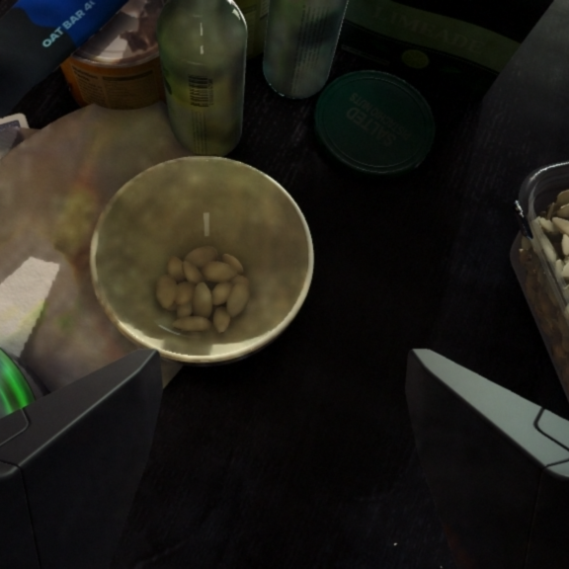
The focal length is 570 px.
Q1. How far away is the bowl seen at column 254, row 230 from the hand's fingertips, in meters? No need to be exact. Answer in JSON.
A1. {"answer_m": 0.23}

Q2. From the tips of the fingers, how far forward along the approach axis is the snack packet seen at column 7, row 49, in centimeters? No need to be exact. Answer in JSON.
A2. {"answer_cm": 23}

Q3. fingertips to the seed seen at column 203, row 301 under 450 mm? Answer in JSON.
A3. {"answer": true}

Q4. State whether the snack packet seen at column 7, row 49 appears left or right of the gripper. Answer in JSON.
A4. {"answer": "left"}

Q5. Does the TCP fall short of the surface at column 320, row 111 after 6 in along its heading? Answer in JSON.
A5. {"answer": true}

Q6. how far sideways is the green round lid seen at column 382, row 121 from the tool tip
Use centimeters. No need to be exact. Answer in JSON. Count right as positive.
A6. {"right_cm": 7}

